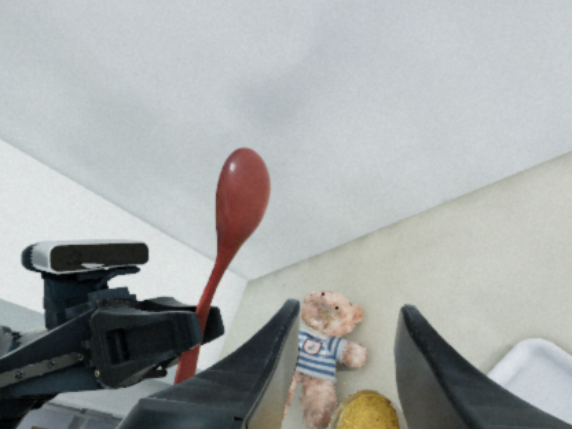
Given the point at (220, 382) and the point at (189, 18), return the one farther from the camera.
point at (189, 18)
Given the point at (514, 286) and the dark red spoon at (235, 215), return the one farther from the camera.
point at (514, 286)
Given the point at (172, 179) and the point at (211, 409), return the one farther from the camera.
point at (172, 179)
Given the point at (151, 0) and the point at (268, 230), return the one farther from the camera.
point at (268, 230)
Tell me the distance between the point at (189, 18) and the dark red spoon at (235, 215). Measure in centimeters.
48.6
